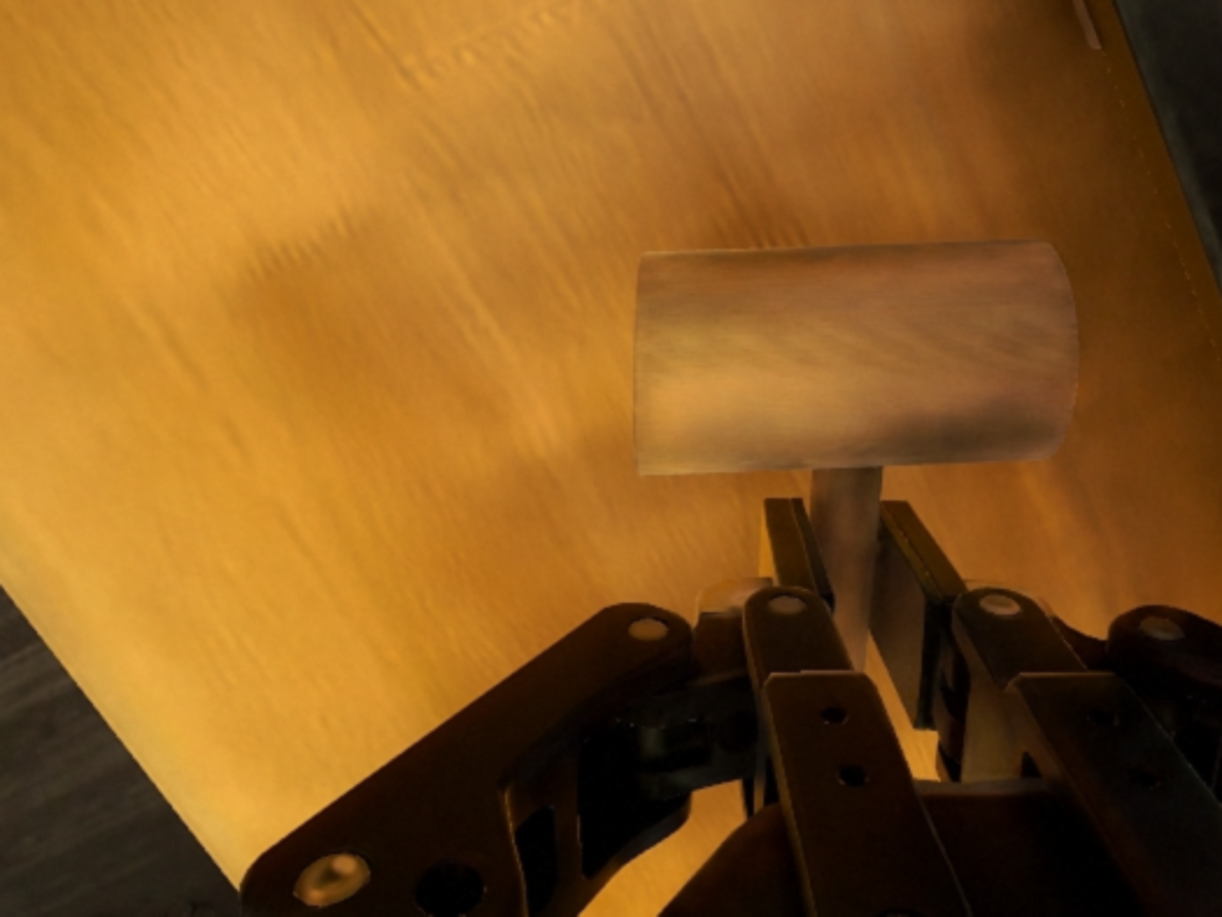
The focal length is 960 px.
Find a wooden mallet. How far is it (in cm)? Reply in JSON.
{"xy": [904, 327], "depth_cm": 13.4}
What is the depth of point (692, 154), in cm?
21.7
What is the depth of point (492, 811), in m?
0.086
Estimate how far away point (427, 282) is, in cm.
22.5
